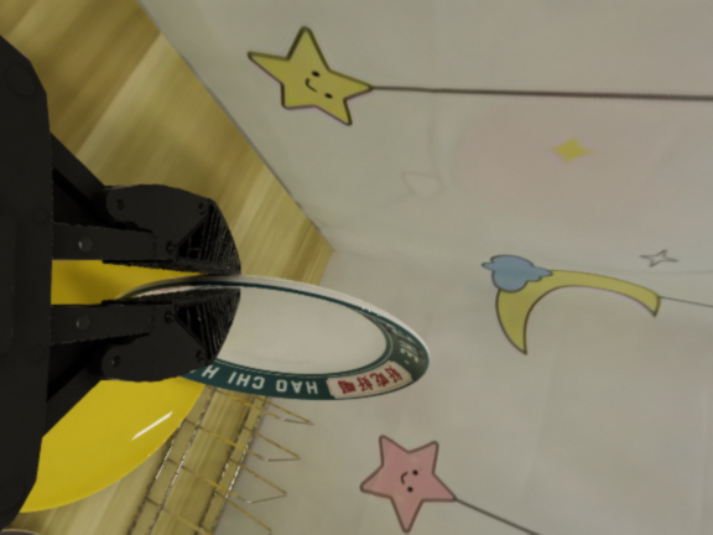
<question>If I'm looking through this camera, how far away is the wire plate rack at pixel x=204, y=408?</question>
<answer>37.9 centimetres from the camera.</answer>
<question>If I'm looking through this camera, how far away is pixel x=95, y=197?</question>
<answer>10.1 centimetres from the camera.</answer>
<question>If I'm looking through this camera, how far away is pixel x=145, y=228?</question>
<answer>11.5 centimetres from the camera.</answer>
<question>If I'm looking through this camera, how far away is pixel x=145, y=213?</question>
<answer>11.5 centimetres from the camera.</answer>
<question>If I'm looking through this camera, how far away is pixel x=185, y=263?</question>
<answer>13.5 centimetres from the camera.</answer>
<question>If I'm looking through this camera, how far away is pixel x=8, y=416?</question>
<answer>6.3 centimetres from the camera.</answer>
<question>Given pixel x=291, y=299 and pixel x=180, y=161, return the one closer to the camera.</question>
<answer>Pretty sure it's pixel x=291, y=299.</answer>
